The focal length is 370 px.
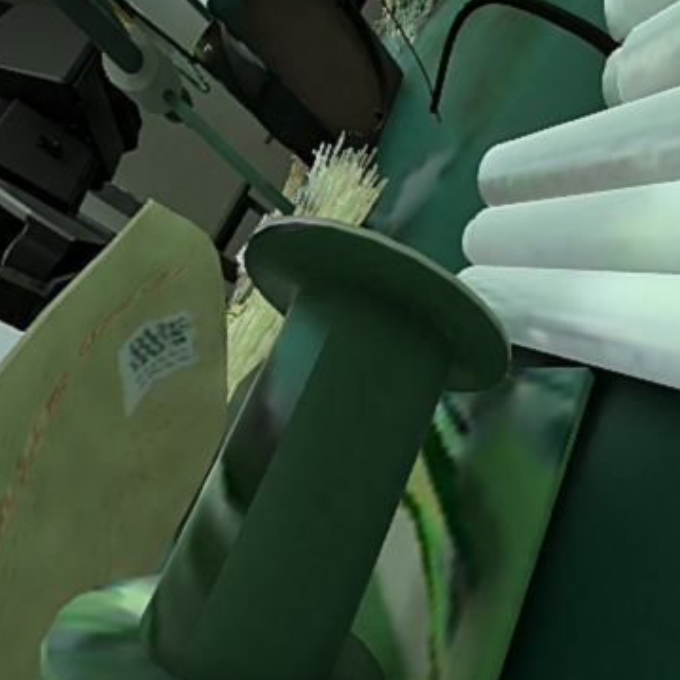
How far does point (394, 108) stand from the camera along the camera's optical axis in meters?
0.355

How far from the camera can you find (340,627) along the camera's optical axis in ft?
0.172

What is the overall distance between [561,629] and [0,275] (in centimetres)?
34.0

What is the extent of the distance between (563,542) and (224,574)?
2.42 inches

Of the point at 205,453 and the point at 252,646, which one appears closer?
the point at 252,646

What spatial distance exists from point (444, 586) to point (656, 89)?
13.2cm

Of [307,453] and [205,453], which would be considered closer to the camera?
[307,453]

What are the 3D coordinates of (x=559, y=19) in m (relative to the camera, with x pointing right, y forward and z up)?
(0.075, 0.137, 0.098)

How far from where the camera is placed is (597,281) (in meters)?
0.067

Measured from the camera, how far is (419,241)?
18.7 centimetres

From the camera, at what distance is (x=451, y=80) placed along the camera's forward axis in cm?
26.9

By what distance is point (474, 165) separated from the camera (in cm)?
18.1

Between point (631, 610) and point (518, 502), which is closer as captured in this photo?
point (631, 610)

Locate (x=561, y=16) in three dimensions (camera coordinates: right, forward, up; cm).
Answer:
(7.5, 13.6, 9.8)

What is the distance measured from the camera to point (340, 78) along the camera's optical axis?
0.347m

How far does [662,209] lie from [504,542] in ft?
0.228

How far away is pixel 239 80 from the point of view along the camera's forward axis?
1.074 ft
